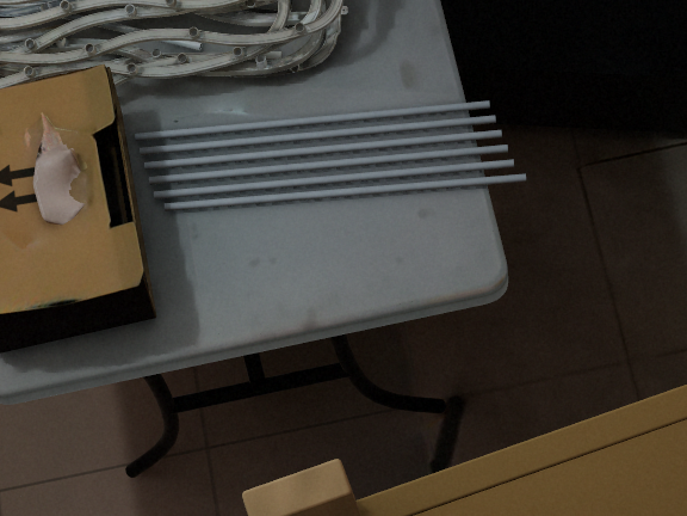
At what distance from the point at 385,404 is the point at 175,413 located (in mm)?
360

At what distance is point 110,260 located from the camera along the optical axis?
235.7 cm

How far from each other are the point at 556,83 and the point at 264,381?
73.7 cm

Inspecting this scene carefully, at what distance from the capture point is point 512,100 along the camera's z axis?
321.4 cm

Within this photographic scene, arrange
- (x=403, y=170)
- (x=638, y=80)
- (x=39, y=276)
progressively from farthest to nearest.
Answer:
(x=638, y=80) → (x=403, y=170) → (x=39, y=276)

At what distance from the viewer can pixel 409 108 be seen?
2.55 meters

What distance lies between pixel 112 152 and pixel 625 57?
1025 millimetres

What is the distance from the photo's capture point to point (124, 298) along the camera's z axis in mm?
2398

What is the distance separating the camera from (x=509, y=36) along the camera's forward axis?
3132 millimetres

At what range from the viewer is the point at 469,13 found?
3.16 meters

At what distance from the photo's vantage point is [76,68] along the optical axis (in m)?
2.56

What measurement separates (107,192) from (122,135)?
8.3 centimetres

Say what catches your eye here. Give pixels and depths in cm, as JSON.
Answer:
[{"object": "white pole", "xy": [508, 178], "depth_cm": 249.4}, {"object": "crumpled whitish scrap", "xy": [59, 166], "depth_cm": 239.3}]

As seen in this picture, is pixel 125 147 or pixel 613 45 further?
pixel 613 45

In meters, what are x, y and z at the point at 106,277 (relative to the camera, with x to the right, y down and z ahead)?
(-0.303, 0.025, 2.349)

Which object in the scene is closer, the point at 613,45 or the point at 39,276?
the point at 39,276

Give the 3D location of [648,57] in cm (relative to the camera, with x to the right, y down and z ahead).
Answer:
(51.2, -33.5, 308.9)

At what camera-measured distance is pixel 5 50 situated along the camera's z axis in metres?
2.63
